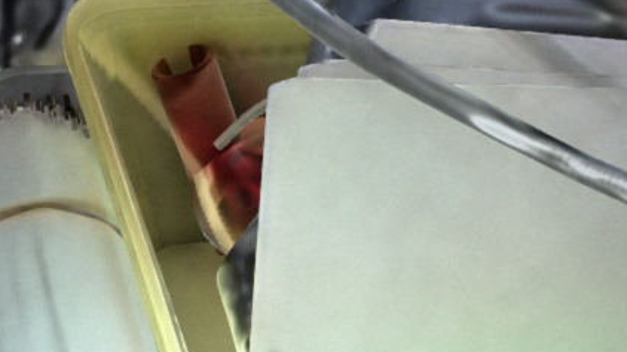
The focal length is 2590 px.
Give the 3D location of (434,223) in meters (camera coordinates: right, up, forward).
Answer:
(0.024, -0.010, 0.522)

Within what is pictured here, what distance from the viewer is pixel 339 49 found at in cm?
43.7

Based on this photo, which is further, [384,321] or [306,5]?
[384,321]

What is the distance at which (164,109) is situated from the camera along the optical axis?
0.625 meters

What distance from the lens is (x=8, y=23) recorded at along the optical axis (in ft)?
2.143

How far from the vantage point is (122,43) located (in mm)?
620

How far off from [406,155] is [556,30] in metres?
0.050

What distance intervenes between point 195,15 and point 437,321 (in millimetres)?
129

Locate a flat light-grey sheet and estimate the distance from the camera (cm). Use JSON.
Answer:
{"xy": [525, 75], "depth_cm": 51.7}

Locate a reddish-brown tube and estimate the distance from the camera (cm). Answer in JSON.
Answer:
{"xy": [190, 104], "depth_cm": 61.9}

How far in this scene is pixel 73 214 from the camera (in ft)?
1.965

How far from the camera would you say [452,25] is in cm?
51.5

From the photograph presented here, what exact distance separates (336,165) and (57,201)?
4.11 inches

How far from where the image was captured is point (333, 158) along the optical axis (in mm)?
517

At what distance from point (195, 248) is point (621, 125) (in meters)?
0.164

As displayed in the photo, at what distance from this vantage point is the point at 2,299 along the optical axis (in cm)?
57.8

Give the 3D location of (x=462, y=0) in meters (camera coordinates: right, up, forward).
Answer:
(0.031, 0.036, 0.539)

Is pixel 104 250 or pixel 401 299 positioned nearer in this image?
pixel 401 299

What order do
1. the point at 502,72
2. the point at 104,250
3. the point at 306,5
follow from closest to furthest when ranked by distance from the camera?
the point at 306,5, the point at 502,72, the point at 104,250
